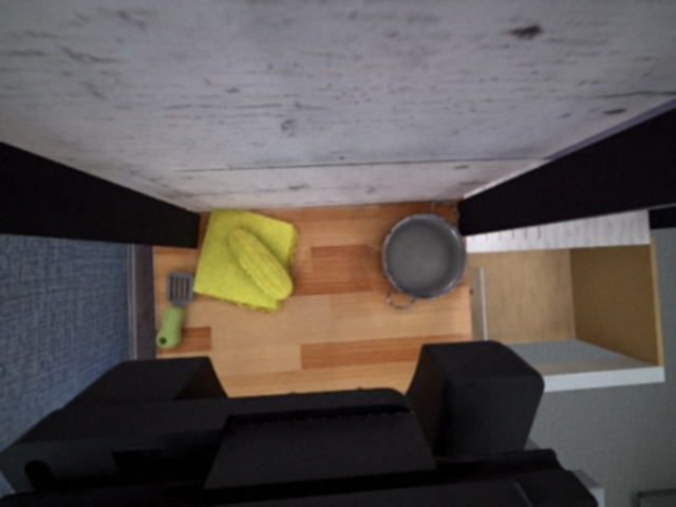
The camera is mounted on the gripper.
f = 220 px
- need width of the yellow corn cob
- 3.2 cm.
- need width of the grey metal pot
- 10.5 cm.
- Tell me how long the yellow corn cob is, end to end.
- 9.7 cm.
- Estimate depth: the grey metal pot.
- 28.1 cm.
